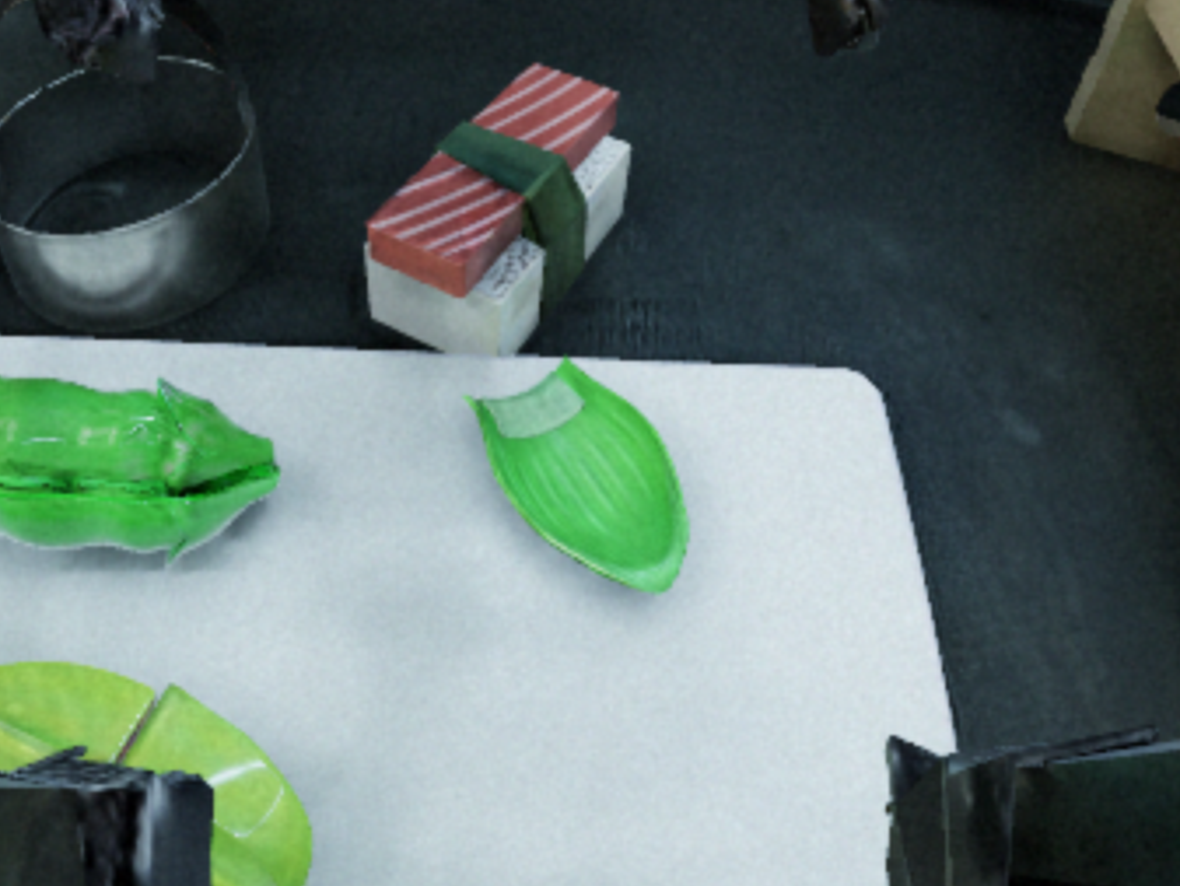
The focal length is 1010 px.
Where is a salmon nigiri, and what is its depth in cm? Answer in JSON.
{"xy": [523, 239], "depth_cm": 22.7}
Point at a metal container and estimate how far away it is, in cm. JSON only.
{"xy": [180, 250], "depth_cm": 22.8}
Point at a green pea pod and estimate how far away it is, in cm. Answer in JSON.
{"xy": [5, 450], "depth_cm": 17.0}
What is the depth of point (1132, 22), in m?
0.274
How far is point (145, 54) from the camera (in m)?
0.093
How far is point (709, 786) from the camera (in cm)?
16.6
